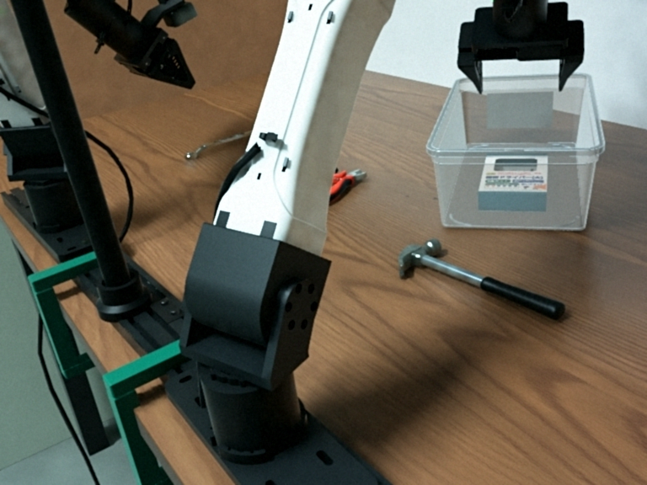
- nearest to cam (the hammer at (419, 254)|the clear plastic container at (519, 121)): the hammer
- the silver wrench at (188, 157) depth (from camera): 112.5 cm
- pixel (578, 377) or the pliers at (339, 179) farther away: the pliers at (339, 179)
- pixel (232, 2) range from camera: 153.6 cm
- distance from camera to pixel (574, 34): 77.1 cm
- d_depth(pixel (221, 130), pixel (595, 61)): 19.8 cm
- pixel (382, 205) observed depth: 88.7 cm
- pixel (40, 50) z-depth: 56.1 cm
